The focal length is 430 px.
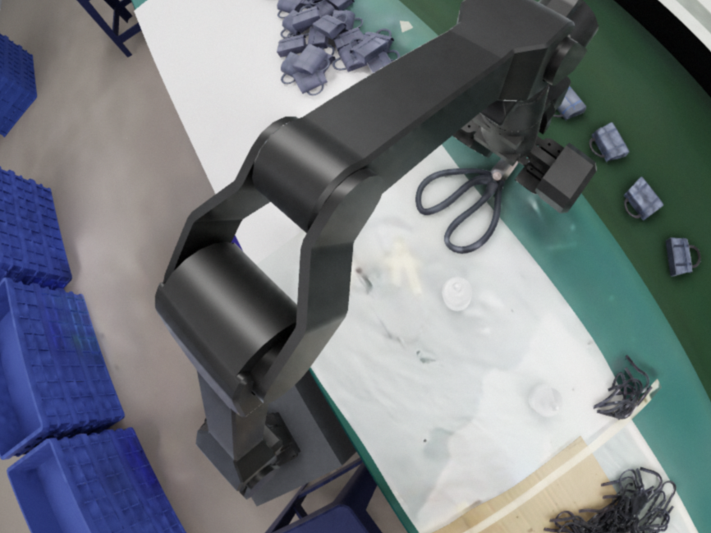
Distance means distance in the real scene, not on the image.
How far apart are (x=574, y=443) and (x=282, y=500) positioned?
1.091 m

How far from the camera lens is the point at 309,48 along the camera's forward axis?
22.47 inches

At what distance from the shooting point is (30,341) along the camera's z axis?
3.880 feet

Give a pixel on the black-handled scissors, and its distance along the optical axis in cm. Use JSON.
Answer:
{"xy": [486, 176], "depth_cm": 49.8}

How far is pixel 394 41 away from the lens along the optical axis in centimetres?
57.7

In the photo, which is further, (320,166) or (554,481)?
(554,481)

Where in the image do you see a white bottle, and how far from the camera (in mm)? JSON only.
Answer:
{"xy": [462, 300], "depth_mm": 424}

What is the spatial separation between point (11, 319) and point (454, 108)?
1.847 meters

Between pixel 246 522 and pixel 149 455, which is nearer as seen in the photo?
pixel 246 522

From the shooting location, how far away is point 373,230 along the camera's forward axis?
20.96 inches

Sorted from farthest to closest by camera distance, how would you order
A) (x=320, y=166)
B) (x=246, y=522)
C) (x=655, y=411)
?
(x=246, y=522)
(x=655, y=411)
(x=320, y=166)

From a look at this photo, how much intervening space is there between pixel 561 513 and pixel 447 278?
32.2 cm

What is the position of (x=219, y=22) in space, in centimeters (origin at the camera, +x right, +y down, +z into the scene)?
(-24.9, -44.9, 67.4)

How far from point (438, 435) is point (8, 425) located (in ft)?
5.410

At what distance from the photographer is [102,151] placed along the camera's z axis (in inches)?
67.10

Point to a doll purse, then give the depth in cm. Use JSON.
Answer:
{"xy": [644, 207], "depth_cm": 43.9}

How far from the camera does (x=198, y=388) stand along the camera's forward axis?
1371mm

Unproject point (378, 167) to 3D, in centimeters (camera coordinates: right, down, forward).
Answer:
(1.0, -4.1, 17.4)

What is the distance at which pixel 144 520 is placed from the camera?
1157mm

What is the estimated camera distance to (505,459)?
44.5cm
